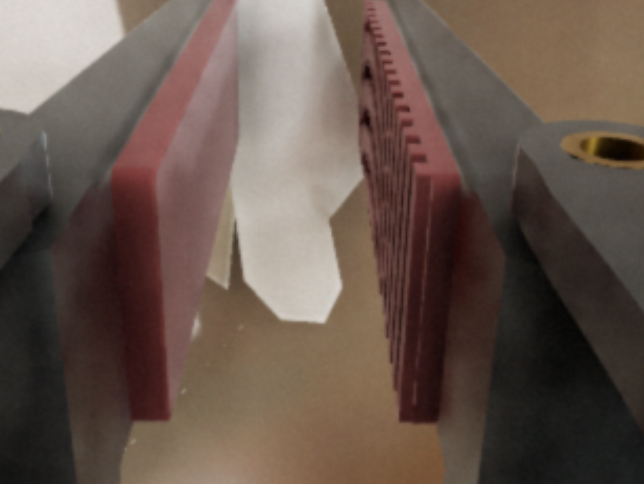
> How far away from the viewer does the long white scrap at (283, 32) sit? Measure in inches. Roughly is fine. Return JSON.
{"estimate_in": 5}
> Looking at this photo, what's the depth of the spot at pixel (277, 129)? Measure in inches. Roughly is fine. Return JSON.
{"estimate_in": 5}
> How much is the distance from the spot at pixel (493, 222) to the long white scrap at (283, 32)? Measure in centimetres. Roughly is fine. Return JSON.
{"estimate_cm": 8}
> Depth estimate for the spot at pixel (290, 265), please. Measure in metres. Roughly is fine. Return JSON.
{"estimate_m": 0.14}
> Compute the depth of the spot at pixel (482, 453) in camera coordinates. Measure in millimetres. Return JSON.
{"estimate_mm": 50}
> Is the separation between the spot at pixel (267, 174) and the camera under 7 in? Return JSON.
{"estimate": true}
